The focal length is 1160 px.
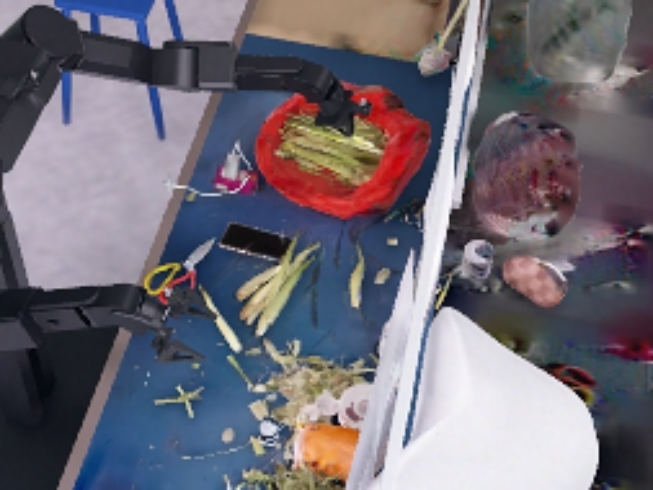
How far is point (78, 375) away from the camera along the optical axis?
10.264 ft

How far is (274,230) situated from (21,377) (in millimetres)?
718

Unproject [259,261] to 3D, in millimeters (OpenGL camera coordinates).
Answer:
(-153, -38, -2667)

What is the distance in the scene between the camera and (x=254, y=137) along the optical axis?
115.31 inches

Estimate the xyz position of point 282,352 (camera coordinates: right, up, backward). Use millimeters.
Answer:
(-94, -229, -2498)

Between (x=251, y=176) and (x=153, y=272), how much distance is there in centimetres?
35.1

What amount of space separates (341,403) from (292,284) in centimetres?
34.9

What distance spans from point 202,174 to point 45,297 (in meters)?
0.66

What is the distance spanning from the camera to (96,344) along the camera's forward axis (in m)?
3.19

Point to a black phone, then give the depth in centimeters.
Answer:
(277, 246), 268.3 centimeters

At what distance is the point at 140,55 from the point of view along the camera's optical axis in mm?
2546

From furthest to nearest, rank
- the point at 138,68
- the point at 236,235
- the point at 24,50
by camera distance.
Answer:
the point at 236,235 → the point at 138,68 → the point at 24,50

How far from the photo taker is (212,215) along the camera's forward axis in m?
2.76

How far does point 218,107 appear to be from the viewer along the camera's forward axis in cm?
299.8

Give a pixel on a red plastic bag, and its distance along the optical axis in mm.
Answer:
(383, 184), 2695 mm

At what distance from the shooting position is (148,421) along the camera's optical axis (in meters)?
2.38

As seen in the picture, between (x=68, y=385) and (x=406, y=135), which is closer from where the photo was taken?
(x=406, y=135)

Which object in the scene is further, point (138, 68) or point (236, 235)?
point (236, 235)

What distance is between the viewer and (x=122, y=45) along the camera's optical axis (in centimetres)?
248.1
